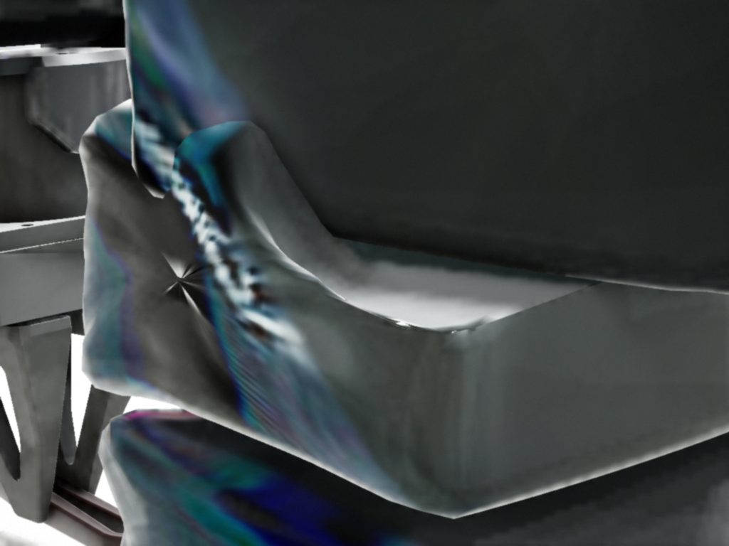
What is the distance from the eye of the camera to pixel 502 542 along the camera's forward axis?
36.5 centimetres

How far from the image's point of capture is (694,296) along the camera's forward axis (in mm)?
364

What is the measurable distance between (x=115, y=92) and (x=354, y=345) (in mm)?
214

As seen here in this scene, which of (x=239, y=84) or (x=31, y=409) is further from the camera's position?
(x=31, y=409)

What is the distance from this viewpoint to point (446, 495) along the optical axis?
0.996 feet

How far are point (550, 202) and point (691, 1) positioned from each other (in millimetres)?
48

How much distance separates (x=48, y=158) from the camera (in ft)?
1.599

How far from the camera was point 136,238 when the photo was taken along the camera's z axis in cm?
36.4

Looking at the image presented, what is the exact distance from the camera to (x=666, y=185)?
32.0cm

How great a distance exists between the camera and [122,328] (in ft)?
1.238

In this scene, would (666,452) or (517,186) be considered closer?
(517,186)

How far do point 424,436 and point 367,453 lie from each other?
14 mm

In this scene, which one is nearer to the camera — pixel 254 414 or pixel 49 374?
pixel 254 414

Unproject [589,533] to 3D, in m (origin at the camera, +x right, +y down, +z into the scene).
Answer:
(0.052, 0.061, 0.374)

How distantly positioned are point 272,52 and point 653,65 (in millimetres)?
80

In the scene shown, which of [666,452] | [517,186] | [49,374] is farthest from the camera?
[49,374]

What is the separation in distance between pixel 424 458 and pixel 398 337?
2.3 cm

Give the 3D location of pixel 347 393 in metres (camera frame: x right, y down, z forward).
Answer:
(-0.003, 0.023, 0.309)

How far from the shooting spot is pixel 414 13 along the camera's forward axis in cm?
33.4

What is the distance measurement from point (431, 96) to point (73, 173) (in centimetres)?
19.0

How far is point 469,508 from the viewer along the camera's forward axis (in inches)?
12.05

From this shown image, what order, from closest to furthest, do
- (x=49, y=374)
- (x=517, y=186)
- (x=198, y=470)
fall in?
(x=517, y=186) → (x=198, y=470) → (x=49, y=374)

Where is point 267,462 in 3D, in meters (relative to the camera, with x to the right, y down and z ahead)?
(-0.024, 0.047, 0.401)
